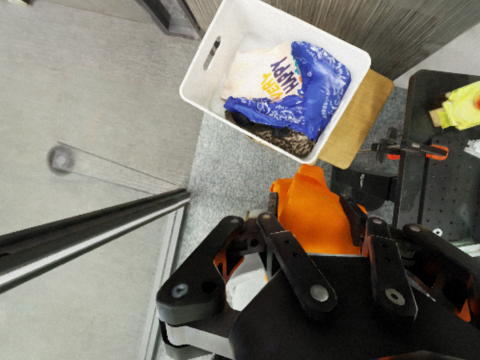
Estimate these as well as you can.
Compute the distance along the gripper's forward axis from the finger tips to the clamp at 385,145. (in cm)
Looks like 35.0 centimeters.
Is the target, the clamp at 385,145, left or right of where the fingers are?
Looks like right.
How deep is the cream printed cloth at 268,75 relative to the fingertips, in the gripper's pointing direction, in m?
0.409 meters or so.
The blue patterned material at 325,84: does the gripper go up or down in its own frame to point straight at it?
Move up.
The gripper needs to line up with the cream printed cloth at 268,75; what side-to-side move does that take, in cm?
From here, 4.7 centimeters left.
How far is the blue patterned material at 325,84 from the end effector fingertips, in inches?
approx 16.7 inches
